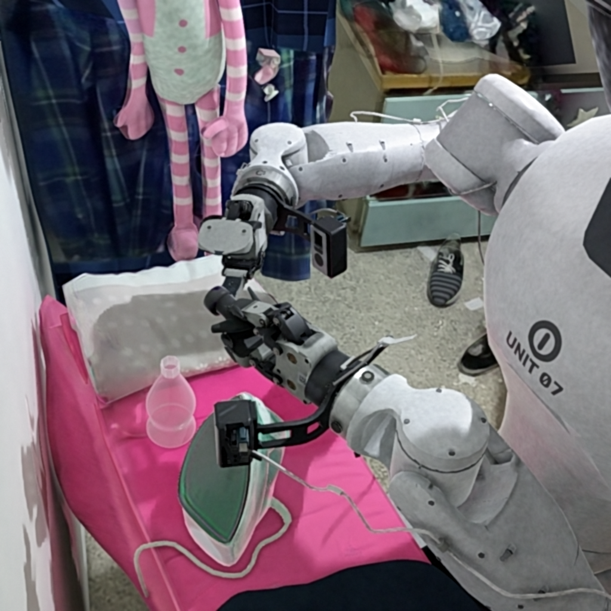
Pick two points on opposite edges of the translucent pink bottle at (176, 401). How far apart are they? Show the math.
True span ≈ 6.5 cm
Edges: (146, 401), (195, 401)
Span in pixels = 195 − 146 = 49 px
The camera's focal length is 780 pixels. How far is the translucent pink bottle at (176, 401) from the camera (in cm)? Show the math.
Depth = focal length × true span / span in pixels = 780 × 6.5 / 49 = 103.5 cm
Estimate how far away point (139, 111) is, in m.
1.216
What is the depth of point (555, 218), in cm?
66.4
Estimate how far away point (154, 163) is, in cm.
132.8
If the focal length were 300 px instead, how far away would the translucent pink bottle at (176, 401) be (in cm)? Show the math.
Depth = focal length × true span / span in pixels = 300 × 6.5 / 49 = 39.8 cm
